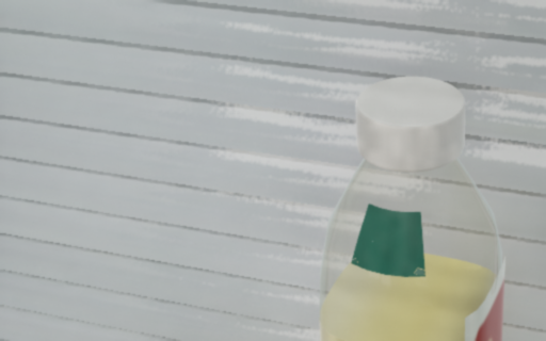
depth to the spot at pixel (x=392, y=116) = 42.6 cm
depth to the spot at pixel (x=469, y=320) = 44.3 cm
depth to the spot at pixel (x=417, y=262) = 43.5 cm
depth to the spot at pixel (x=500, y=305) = 47.4 cm
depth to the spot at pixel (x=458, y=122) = 42.7 cm
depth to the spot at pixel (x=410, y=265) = 43.5 cm
